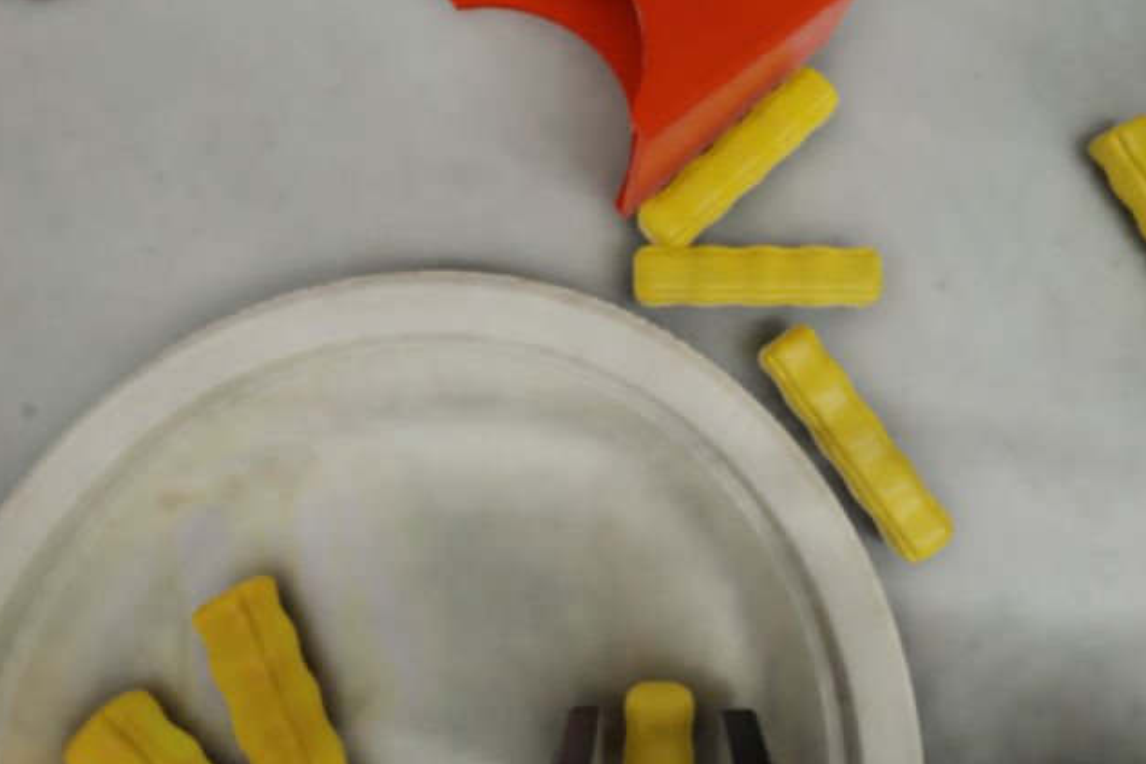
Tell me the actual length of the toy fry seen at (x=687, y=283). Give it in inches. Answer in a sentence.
The longest measurement of the toy fry seen at (x=687, y=283) is around 2.0 inches.

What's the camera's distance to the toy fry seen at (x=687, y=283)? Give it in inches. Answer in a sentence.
The camera sees the toy fry seen at (x=687, y=283) at a depth of 4.4 inches.

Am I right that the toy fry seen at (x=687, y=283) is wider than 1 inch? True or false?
false

